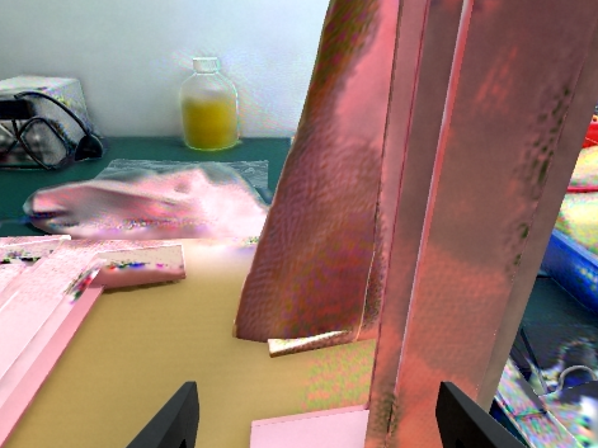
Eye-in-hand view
Question: What's the depth of the spot at pixel column 1, row 287 in this frame?
Answer: From where the picture was taken, the spot at pixel column 1, row 287 is about 303 mm away.

Question: Which is closest to the camera between the spot at pixel column 541, row 423 and the spot at pixel column 203, row 447?
Answer: The spot at pixel column 541, row 423 and the spot at pixel column 203, row 447 differ in depth, and the closer of them is the spot at pixel column 203, row 447.

Question: Which is the more faraway one, the spot at pixel column 13, row 399 or the spot at pixel column 221, row 206?
Answer: Given the spot at pixel column 13, row 399 and the spot at pixel column 221, row 206, the farther one from the lens is the spot at pixel column 221, row 206.

Question: The spot at pixel column 1, row 287 is how far from the spot at pixel column 221, row 206?
Answer: distance from the spot at pixel column 221, row 206 to the spot at pixel column 1, row 287 is roughly 300 mm

Question: What's the camera's distance to the spot at pixel column 249, row 391?
Answer: Looking through the camera, the spot at pixel column 249, row 391 is about 276 mm away.

Question: 190 mm: is the spot at pixel column 361, row 343 farther than that from the camera?
Answer: yes

Question: I'd like to know the distance between the spot at pixel column 541, row 423 and the spot at pixel column 249, row 391.
Answer: A string stretched from the spot at pixel column 541, row 423 to the spot at pixel column 249, row 391 would measure 229 mm.

